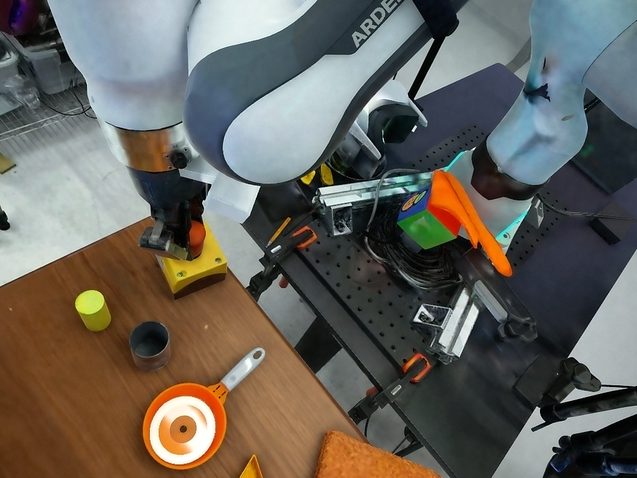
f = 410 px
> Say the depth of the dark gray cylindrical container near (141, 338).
20.0 inches, roughly.
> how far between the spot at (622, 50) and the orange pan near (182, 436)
They're about 25.6 inches apart.
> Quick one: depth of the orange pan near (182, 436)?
Looks like 18.6 inches.
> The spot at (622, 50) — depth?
The spot at (622, 50) sits about 17.5 inches away.
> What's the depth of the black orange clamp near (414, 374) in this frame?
It's roughly 22.8 inches from the lens.
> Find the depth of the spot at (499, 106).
Maybe 43.3 inches.
